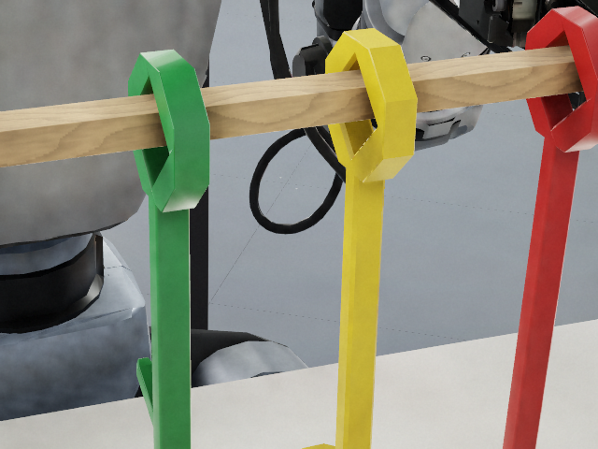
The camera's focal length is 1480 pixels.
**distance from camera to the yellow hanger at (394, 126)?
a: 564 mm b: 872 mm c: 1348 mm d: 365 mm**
d: 365 mm

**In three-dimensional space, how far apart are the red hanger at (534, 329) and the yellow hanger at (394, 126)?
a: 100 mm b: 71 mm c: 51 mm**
a: 100 mm

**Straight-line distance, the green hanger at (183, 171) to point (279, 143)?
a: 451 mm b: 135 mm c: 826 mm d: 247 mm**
a: 451 mm

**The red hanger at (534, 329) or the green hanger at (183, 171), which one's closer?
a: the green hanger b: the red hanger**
a: the green hanger

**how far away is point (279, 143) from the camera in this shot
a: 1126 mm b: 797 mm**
b: 797 mm

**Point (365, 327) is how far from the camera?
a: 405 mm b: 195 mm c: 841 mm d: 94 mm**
a: 405 mm

